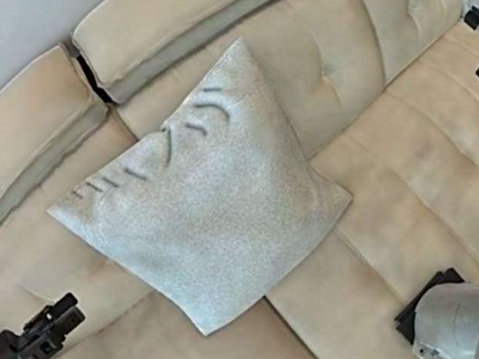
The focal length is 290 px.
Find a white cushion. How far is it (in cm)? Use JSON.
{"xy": [235, 200], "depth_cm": 40.5}
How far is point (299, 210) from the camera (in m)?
0.455
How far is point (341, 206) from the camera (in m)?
0.563
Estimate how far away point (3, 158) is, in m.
0.387
